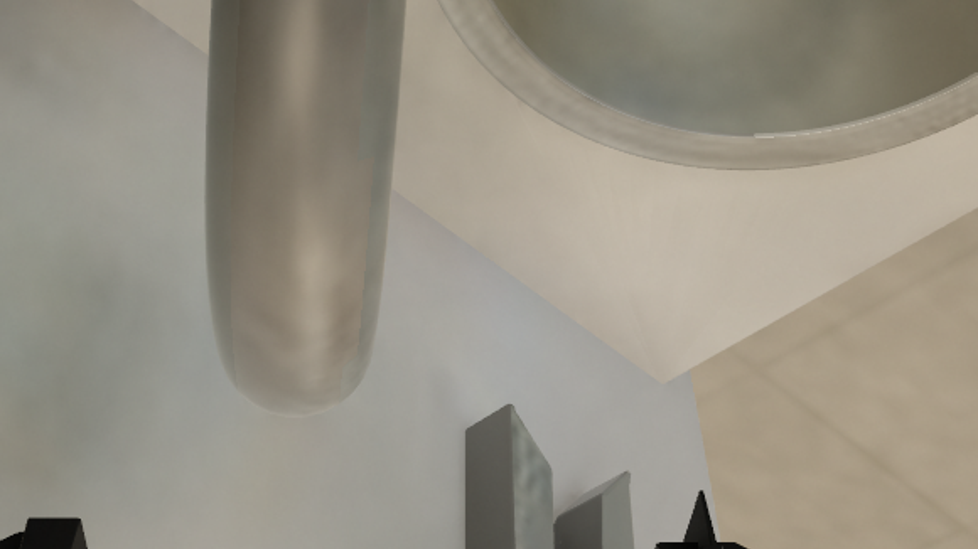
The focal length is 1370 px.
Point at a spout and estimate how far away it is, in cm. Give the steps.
Pixel: (297, 46)
Edge pixels: (209, 45), (402, 57)
Span in the image = sqrt((402 - 209)**2 + (57 - 45)**2) = 193 px
True span ~ 1.9 cm
Depth = focal length * true span / span in the image = 1370 * 1.9 / 193 = 13.5 cm
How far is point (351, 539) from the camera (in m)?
0.26
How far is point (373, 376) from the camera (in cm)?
29.6
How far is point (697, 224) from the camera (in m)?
0.35
